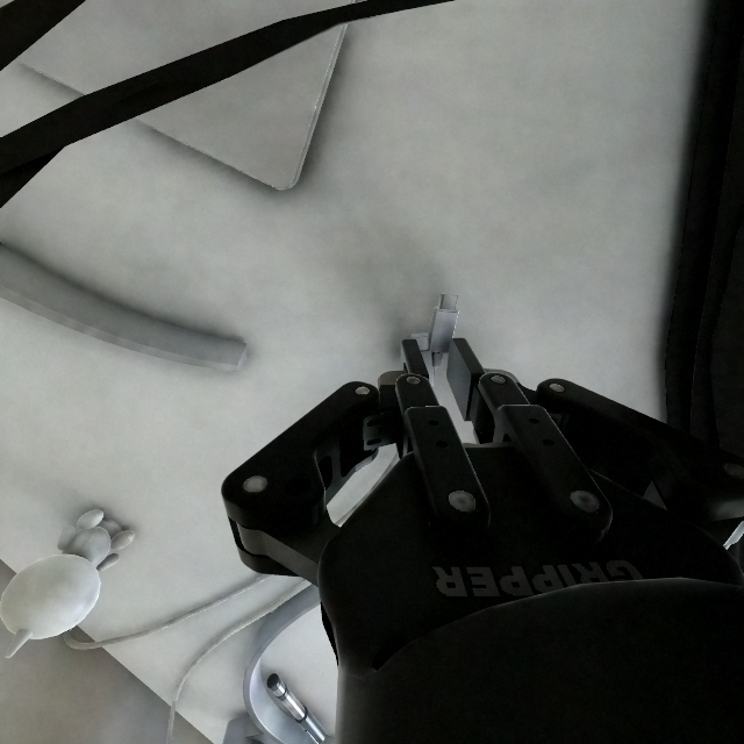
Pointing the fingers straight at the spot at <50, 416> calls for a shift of 201 millimetres left and 38 millimetres down.
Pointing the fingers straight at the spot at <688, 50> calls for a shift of 82 millimetres right and 114 millimetres up.
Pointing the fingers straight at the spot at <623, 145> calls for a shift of 69 millimetres right and 86 millimetres up.
